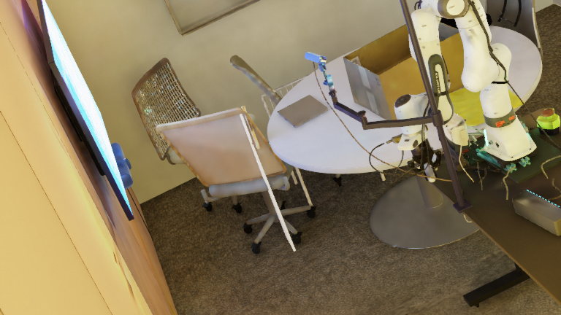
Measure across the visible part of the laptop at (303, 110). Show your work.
Actual span ≈ 20.2 cm
Edges: (285, 120), (320, 102)
Span in pixels = √((320 − 285)² + (120 − 102)²) = 39 px
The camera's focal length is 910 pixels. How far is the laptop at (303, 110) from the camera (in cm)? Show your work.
Distance from the camera = focal length × actual span / span in pixels = 910 × 20.2 / 39 = 471.3 cm
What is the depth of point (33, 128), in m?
2.49
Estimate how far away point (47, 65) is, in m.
3.82
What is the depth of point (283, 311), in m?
4.47
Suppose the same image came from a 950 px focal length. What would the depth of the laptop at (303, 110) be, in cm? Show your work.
Distance from the camera = focal length × actual span / span in pixels = 950 × 20.2 / 39 = 492.1 cm
